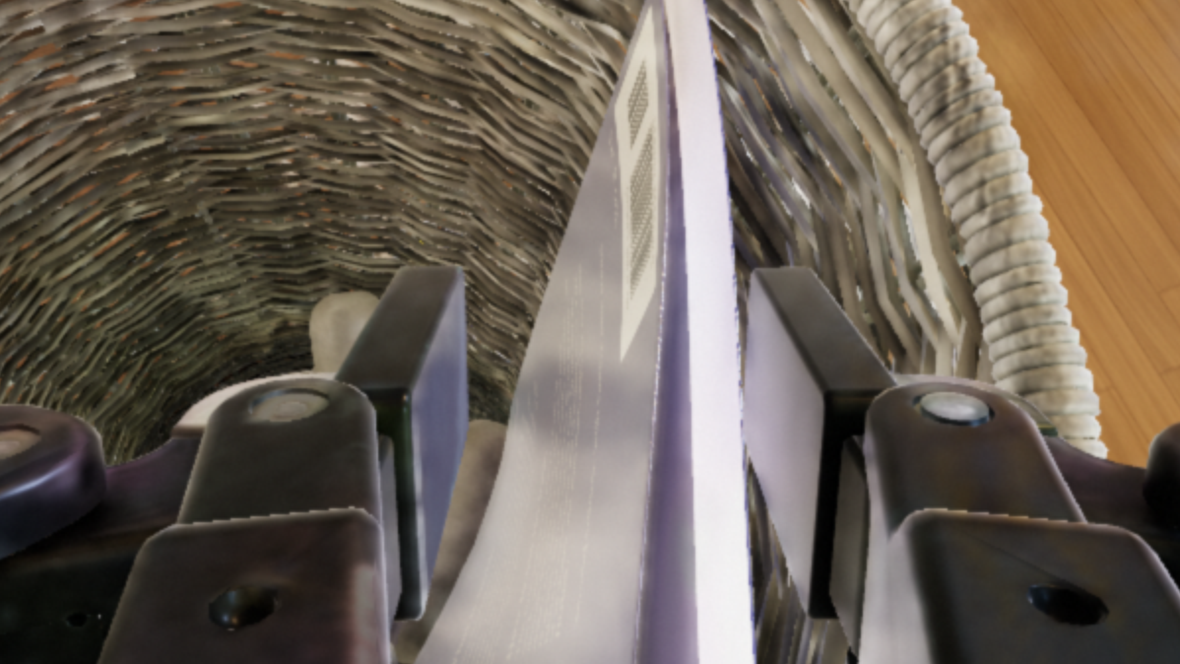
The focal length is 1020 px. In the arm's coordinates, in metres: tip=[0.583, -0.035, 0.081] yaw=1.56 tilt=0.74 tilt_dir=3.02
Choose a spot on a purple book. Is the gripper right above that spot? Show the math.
Purple book: pixel (615, 613)
Spot straight below the gripper: (534, 547)
Error right in the picture ≈ 0.005 m
Error up in the picture ≈ -0.026 m
Picture right, in the arm's axes = (cos(yaw), sin(yaw)) = (cos(1.56), sin(1.56)) = (0.011, 1.000)
Picture up, in the arm's axes = (-sin(yaw), cos(yaw)) = (-1.000, 0.011)
Move = error right × picture right + error up × picture up = 0.005 × (0.011, 1.000) + (-0.026) × (-1.000, 0.011) = (0.026, 0.005) m
New position = tip + move = (0.583, -0.035) + (0.026, 0.005) = (0.609, -0.030) m
Distance to move = √(0.026² + 0.005²) = 0.026 m
Lined up (within 0.02 m)? 0.026 ≥ 0.02, so no
